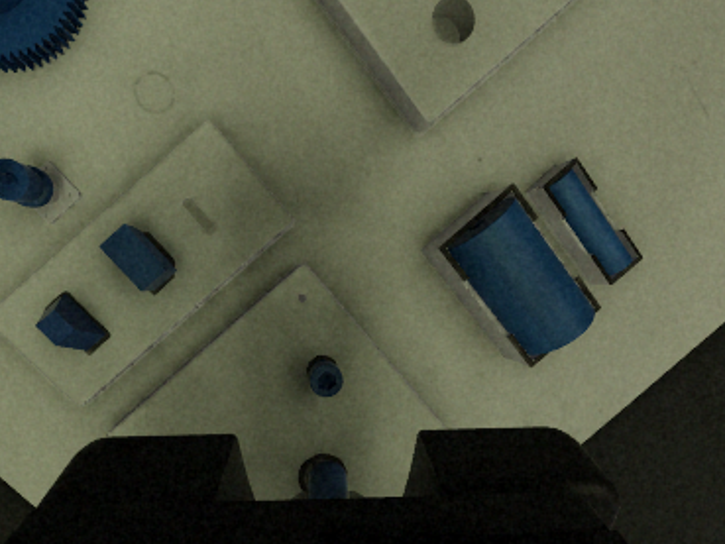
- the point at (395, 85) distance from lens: 17 cm
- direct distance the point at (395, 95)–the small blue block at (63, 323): 15 cm
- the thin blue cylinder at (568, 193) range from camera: 19 cm
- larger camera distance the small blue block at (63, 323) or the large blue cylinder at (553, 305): the large blue cylinder
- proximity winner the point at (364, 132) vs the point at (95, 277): the point at (95, 277)
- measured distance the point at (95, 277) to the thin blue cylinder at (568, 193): 20 cm
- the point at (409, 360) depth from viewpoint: 19 cm
